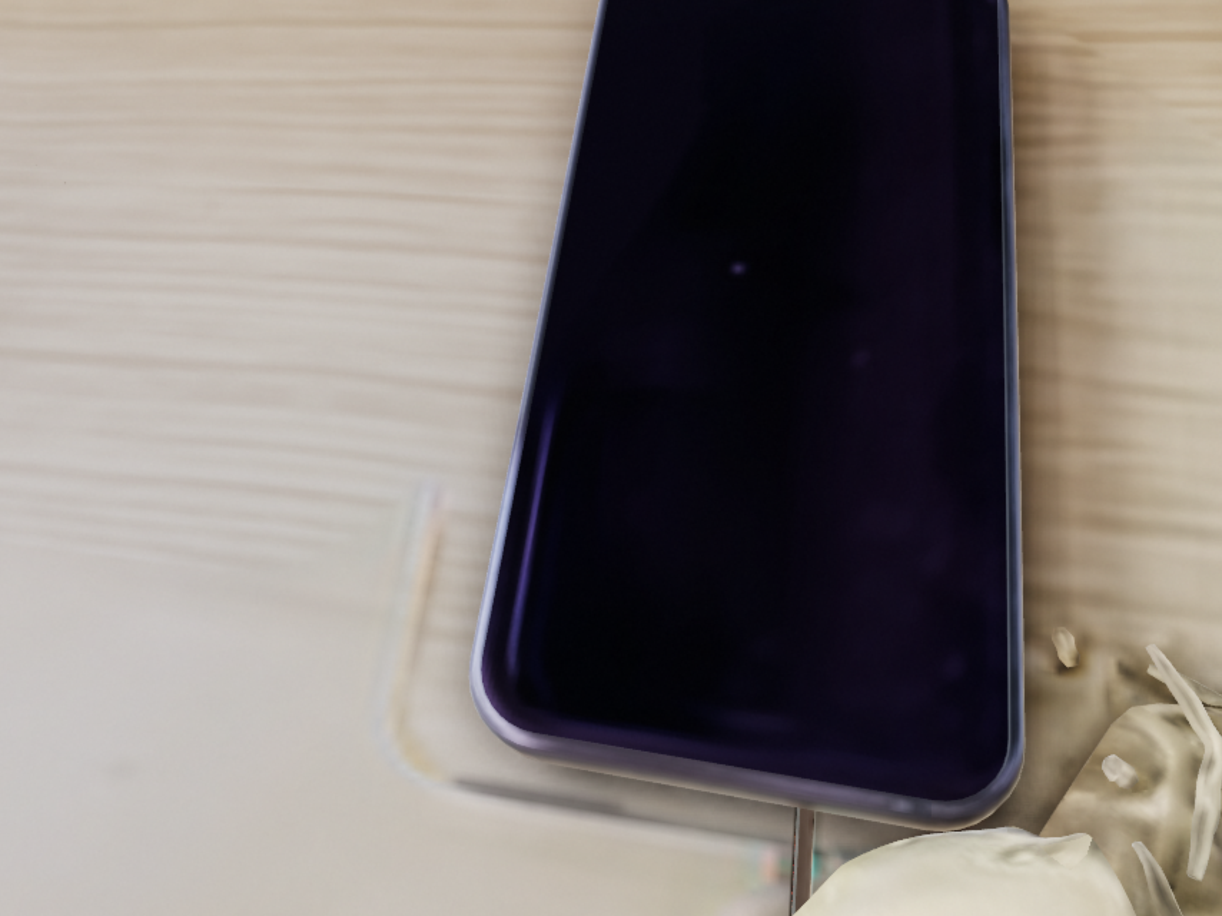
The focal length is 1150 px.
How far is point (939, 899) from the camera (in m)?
0.130
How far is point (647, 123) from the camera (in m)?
0.202
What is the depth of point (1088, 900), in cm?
12.0
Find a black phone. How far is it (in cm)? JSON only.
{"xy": [807, 136], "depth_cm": 19.5}
